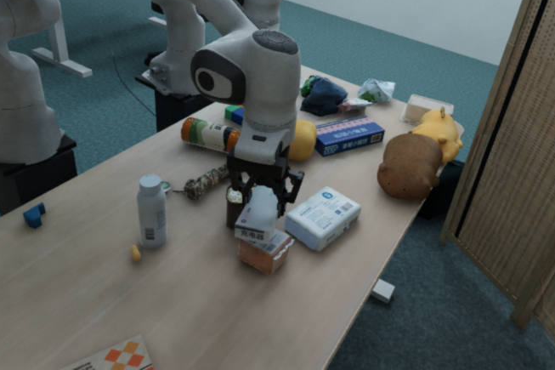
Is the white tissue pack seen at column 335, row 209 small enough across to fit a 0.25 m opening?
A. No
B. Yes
B.
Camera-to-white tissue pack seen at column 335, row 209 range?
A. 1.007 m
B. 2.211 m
A.
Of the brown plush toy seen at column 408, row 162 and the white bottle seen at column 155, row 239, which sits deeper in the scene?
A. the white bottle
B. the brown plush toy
B.
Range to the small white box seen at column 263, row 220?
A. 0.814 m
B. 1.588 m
A.
